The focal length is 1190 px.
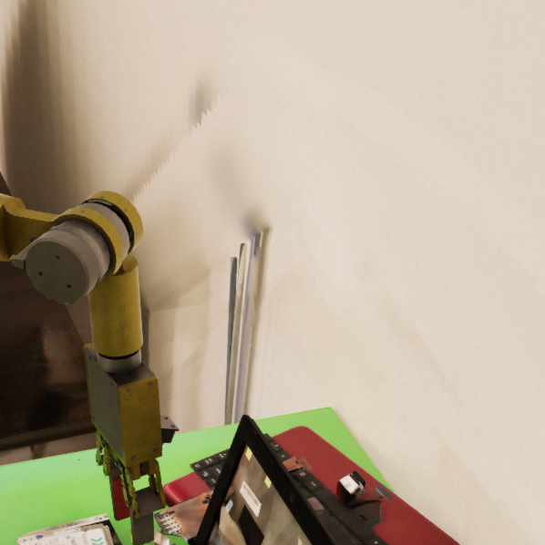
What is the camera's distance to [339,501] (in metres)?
1.271

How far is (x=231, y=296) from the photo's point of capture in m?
1.666

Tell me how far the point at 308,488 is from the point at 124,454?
0.245 metres

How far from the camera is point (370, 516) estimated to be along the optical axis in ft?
4.094

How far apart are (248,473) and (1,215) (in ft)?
1.119

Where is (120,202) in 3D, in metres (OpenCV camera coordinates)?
(-0.135, -0.062, 1.061)

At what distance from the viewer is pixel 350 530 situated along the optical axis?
1230mm

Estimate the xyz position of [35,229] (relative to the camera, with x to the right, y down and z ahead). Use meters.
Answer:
(-0.209, -0.038, 1.048)

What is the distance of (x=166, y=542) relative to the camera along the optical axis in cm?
124.5

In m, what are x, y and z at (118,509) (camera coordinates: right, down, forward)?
(-0.166, 0.254, 1.256)

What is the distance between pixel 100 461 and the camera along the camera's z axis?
4.091ft

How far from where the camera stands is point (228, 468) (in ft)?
3.854

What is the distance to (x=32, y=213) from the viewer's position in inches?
41.41

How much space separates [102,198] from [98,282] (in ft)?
0.278

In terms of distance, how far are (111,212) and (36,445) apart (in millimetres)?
1575

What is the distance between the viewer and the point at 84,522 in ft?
4.171

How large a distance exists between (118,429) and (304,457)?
0.290 metres
